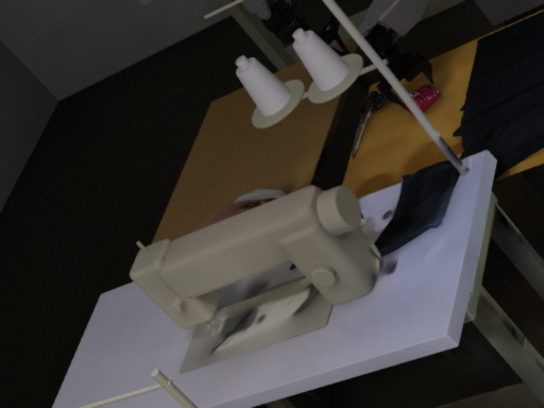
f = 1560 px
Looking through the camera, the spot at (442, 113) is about 383 cm away.
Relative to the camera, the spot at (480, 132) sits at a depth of 363 cm.
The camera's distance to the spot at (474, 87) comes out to 381 cm.
